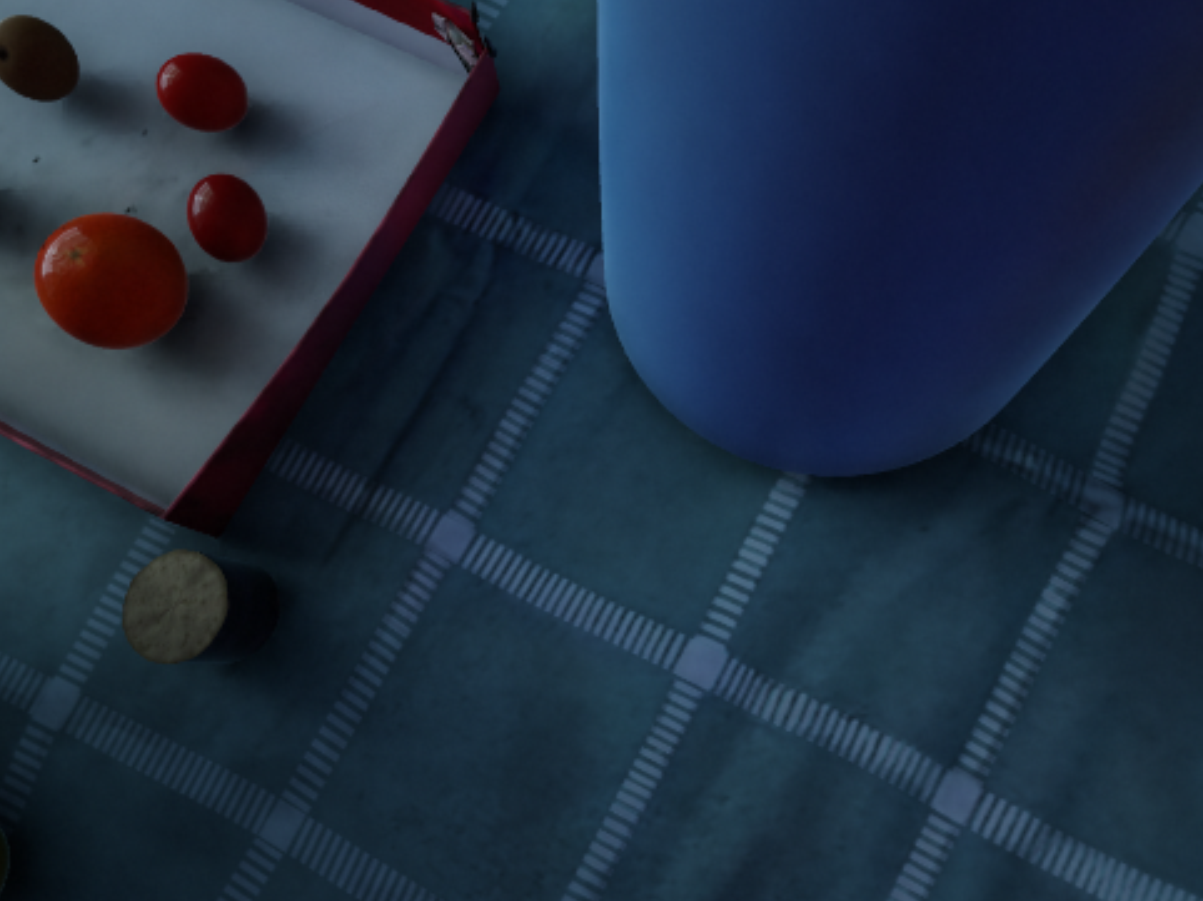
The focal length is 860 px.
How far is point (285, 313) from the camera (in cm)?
29.8
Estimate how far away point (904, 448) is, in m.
0.253
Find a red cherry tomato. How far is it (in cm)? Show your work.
Location: (243, 233)
Edge pixels: (227, 175), (227, 261)
Apparent size = 261 - 175 = 86 px
Physical size: about 2.7 cm
Depth = focal length * physical size / apparent size = 860 * 2.7 / 86 = 27.0 cm
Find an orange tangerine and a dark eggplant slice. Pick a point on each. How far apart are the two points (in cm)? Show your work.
Orange tangerine: pixel (128, 273), depth: about 26.7 cm
Dark eggplant slice: pixel (180, 597), depth: about 25.0 cm
Offset across the image: about 10.2 cm
Depth offset = 26.7 - 25.0 = 1.7 cm
Total distance = sqrt(offset across the image^2 + depth offset^2) = sqrt(10.2^2 + 1.7^2) = 10.3 cm
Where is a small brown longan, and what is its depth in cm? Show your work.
Location: (38, 46)
Edge pixels: (7, 84), (59, 32)
Apparent size = sqrt((59 - 7)^2 + (84 - 32)^2) = 74 px
Physical size: about 2.5 cm
Depth = focal length * physical size / apparent size = 860 * 2.5 / 74 = 29.1 cm
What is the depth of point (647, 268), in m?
0.214
